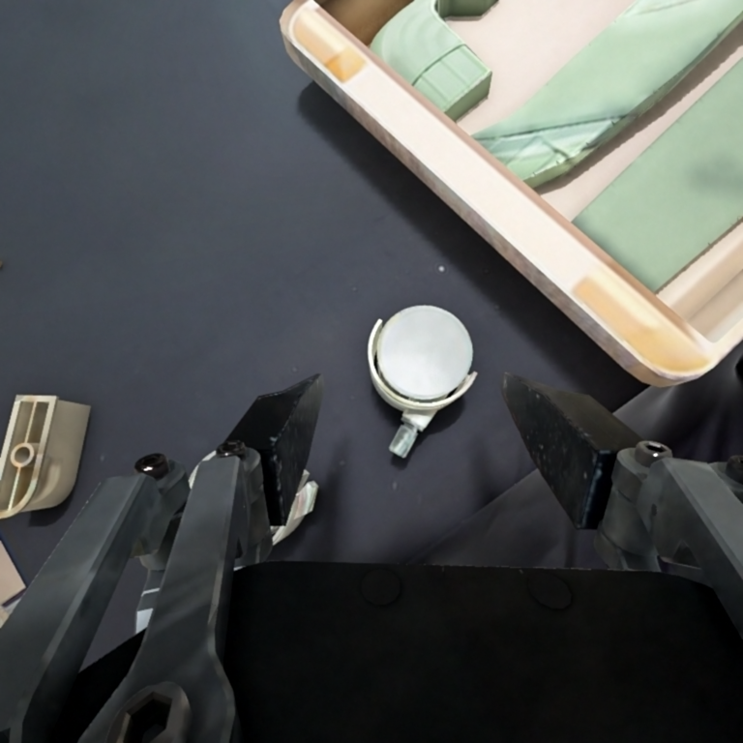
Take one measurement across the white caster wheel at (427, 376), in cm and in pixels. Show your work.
Actual size ≈ 4.3 cm
Edge pixels: (377, 389), (470, 366)
Size in the image = √((470 − 377)² + (389 − 366)²) = 96 px
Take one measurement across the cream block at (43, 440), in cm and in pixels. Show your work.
Actual size ≈ 5.5 cm
Edge pixels: (29, 510), (53, 395)
Size in the image = √((53 − 29)² + (510 − 395)²) = 117 px
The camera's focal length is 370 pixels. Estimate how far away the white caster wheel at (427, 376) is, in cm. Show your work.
Distance = focal length × actual size ÷ size in the image = 370 × 4.3 ÷ 96 = 16.6 cm
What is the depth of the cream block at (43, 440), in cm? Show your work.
Distance = focal length × actual size ÷ size in the image = 370 × 5.5 ÷ 117 = 17.4 cm
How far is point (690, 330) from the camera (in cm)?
15.0
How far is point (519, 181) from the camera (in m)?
0.170
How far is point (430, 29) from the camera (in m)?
0.216
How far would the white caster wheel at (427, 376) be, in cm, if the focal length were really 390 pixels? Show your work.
Distance = focal length × actual size ÷ size in the image = 390 × 4.3 ÷ 96 = 17.5 cm
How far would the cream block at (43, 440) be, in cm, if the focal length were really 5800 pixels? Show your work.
Distance = focal length × actual size ÷ size in the image = 5800 × 5.5 ÷ 117 = 272.6 cm
